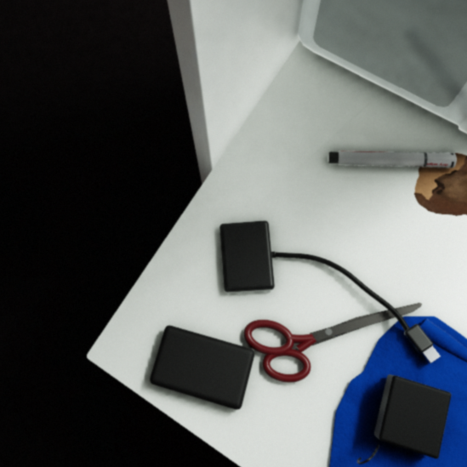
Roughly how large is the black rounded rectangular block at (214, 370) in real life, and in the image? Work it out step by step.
Real size ≈ 9.2 cm
Edges: (157, 354), (248, 380)
Apparent size = √((248 - 157)² + (380 - 354)²) = 95 px
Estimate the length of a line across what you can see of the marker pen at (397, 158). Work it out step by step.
Real size ≈ 13.5 cm
Edges: (327, 156), (456, 160)
Apparent size = √((456 - 327)² + (160 - 156)²) = 129 px
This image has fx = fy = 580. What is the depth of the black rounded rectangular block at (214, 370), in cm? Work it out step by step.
Depth = focal length · real size / apparent size = 580 · 9.2 / 95 = 56.2 cm
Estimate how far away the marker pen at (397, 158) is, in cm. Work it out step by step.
Depth = focal length · real size / apparent size = 580 · 13.5 / 129 = 60.7 cm
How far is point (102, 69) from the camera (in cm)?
155.8
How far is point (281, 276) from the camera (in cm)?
60.3
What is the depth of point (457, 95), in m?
0.574
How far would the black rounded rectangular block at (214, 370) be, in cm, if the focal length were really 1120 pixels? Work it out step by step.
Depth = focal length · real size / apparent size = 1120 · 9.2 / 95 = 108.5 cm
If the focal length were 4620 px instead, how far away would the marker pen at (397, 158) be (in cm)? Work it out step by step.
Depth = focal length · real size / apparent size = 4620 · 13.5 / 129 = 483.5 cm
